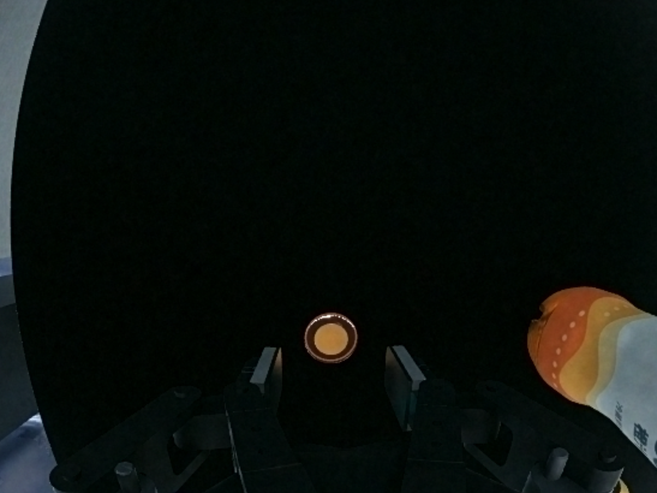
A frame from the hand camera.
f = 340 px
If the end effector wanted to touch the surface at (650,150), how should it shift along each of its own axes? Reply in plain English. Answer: It's 0.259 m to the right, 0.125 m up and 0.042 m forward in the gripper's frame.
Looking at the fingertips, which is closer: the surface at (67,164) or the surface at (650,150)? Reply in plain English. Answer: The closer one is the surface at (67,164).
